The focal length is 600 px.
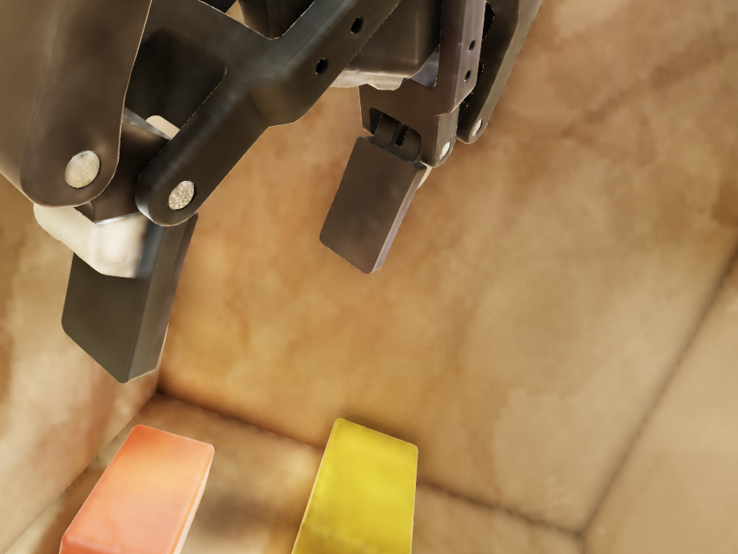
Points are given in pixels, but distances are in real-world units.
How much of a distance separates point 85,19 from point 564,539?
26.6cm

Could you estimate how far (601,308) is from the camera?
23.1 cm

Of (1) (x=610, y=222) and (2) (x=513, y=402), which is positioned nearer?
(1) (x=610, y=222)

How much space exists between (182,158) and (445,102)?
0.262 feet

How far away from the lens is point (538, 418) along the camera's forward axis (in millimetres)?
249

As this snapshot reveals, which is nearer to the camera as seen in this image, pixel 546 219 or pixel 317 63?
pixel 317 63

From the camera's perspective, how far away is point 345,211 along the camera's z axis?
184 mm

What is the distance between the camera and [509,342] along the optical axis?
0.239 m

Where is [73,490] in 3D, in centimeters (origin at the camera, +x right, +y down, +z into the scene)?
(-10.0, 7.2, 19.8)

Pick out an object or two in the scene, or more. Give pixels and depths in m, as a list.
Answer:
- red block (111, 534): 0.162 m
- yellow block (363, 485): 0.214 m

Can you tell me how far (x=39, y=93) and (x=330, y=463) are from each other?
18.1 cm

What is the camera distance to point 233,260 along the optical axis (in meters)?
0.236

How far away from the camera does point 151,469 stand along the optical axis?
0.188 metres

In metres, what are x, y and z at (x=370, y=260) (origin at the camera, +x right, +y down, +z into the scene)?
(0.000, -0.005, 0.184)

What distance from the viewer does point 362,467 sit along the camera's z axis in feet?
0.732

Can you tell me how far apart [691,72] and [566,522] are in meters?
0.183

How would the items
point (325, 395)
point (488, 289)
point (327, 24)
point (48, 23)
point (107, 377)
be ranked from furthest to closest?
point (325, 395), point (488, 289), point (107, 377), point (327, 24), point (48, 23)

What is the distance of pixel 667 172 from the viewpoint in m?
0.213
